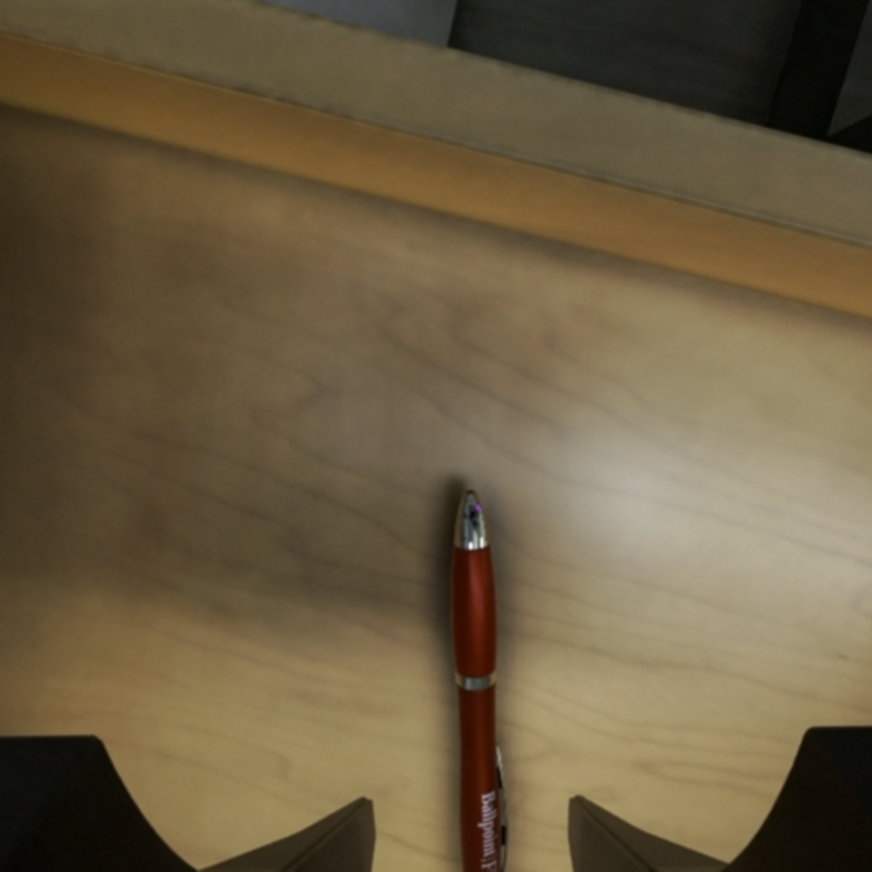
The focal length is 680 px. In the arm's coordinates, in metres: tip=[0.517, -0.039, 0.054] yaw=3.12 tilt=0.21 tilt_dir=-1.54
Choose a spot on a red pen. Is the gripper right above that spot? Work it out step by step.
Red pen: at (485, 771)
Spot straight below the gripper: (472, 692)
Error right in the picture ≈ 0.004 m
Error up in the picture ≈ -0.026 m
Picture right, in the arm's axes = (cos(yaw), sin(yaw)) = (cos(3.12), sin(3.12)) = (-1.000, 0.022)
Picture up, in the arm's axes = (-sin(yaw), cos(yaw)) = (-0.022, -1.000)
Move = error right × picture right + error up × picture up = 0.004 × (-1.000, 0.022) + (-0.026) × (-0.022, -1.000) = (-0.003, 0.026) m
Goal = tip + move = (0.517, -0.039) + (-0.003, 0.026) = (0.514, -0.013) m
Length of the move = √((-0.003)² + 0.026²) = 0.026 m
Lined up (within 0.02 m)? 0.026 ≥ 0.02, so no
